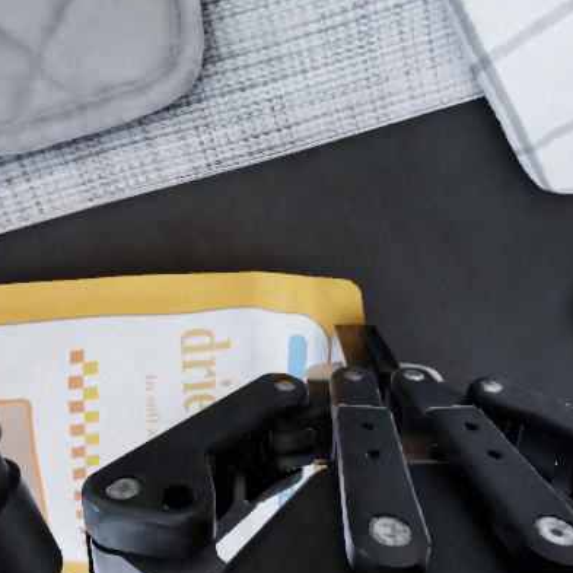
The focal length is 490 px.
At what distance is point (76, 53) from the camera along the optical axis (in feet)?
0.557

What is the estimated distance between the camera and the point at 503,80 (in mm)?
187

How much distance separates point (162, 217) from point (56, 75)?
6.0 cm

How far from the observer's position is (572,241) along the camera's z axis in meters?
0.219

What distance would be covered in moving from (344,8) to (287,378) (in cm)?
13.9

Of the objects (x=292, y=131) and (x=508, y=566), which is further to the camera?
(x=292, y=131)

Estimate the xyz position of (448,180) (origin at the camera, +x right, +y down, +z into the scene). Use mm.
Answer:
(67, -44, 206)

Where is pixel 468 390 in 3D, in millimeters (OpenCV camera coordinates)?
(46, 26, 122)

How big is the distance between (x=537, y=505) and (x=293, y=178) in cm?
15.0

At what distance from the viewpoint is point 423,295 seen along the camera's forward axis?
0.219 meters

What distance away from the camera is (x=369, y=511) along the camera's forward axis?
7.4 centimetres

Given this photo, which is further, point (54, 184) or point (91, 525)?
point (54, 184)

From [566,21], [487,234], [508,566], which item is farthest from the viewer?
[487,234]

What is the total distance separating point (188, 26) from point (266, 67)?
0.030m

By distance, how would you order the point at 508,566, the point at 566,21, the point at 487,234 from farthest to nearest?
1. the point at 487,234
2. the point at 566,21
3. the point at 508,566

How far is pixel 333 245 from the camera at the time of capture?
209 millimetres

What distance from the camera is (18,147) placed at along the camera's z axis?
0.582 ft

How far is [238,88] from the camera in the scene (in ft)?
0.613

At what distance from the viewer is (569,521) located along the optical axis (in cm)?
7.4

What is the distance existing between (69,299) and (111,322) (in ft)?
0.056

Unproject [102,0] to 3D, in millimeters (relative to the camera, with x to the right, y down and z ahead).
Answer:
(-60, -93, 166)

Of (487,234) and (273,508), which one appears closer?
(273,508)

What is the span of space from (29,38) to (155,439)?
0.146 meters
